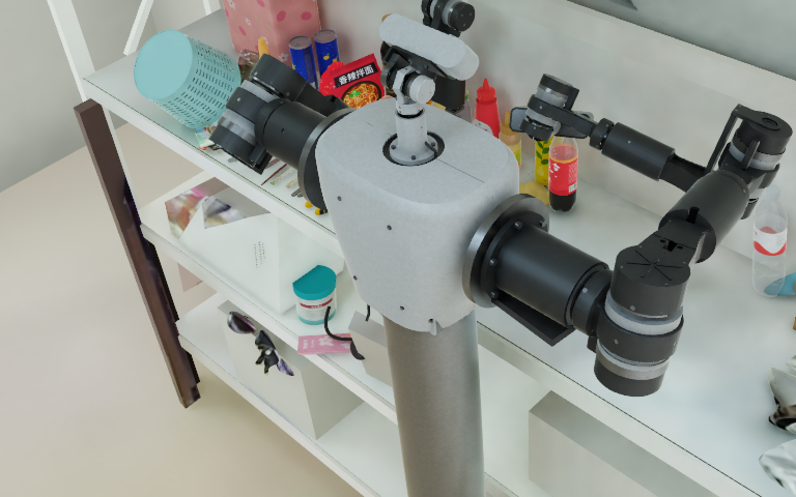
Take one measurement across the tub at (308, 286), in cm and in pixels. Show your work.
True size ≈ 15.2 cm
Edge pixels: (314, 267), (314, 324)
Size in pixels = 324 − 267 = 57 px
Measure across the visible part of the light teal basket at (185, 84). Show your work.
True size ≈ 18.6 cm
Edge pixels: (165, 111), (204, 43)
Size in pixels = √((204 − 165)² + (111 − 43)²) = 78 px
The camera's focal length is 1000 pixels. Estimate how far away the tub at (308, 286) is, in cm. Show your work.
Depth = focal length × true size / size in pixels = 1000 × 15.2 / 57 = 266.7 cm
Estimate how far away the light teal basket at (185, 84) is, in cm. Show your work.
Depth = focal length × true size / size in pixels = 1000 × 18.6 / 78 = 238.5 cm
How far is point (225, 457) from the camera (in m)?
3.333
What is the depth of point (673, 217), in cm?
135.8
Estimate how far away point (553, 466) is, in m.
2.097
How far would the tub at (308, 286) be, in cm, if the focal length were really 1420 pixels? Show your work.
Depth = focal length × true size / size in pixels = 1420 × 15.2 / 57 = 378.7 cm
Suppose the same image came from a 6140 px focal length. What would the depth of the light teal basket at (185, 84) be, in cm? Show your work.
Depth = focal length × true size / size in pixels = 6140 × 18.6 / 78 = 1464.2 cm
